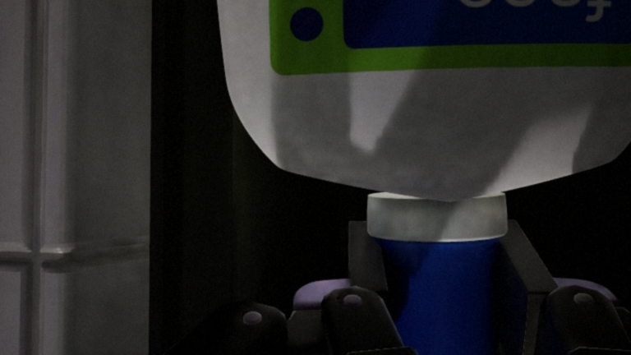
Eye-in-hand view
Along the camera's viewing axis, how much farther is the spot at pixel x=174, y=217 than the spot at pixel x=403, y=145? Tell me briefly.

Looks like 1.6 inches.

Is it more than 10 inches from the camera to the spot at pixel x=426, y=343? Answer yes or no.

no

distance from the spot at pixel x=426, y=343 to the spot at pixel x=66, y=154? Tell me briefly.

Roughly 3.5 inches in a straight line.

Tell me how far into the scene the spot at pixel x=418, y=289 sits, measured from the camera. Tell me briefly.

6.0 inches from the camera.

Give me the depth of the spot at pixel x=66, y=154. Tell me briefly.

Its depth is about 6.0 inches.

How far from the camera would you say the spot at pixel x=435, y=248 is? Tell me briefly.

Around 5.9 inches.

What's the distance to the spot at pixel x=39, y=297 from the camera position? Tell me briefly.

The spot at pixel x=39, y=297 sits about 6.0 inches away.

